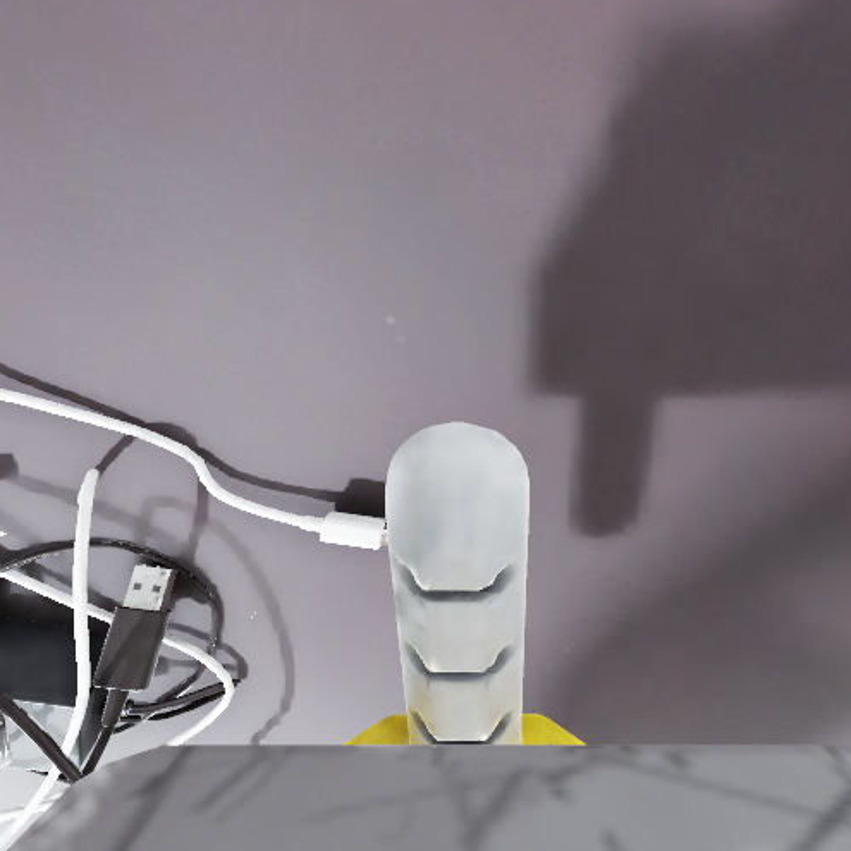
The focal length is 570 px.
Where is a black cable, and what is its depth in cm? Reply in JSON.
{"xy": [116, 669], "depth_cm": 17.1}
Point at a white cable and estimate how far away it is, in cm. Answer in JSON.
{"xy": [370, 537], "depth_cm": 16.4}
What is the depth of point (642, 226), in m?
0.141
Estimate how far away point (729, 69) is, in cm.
12.6
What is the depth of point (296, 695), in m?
0.215
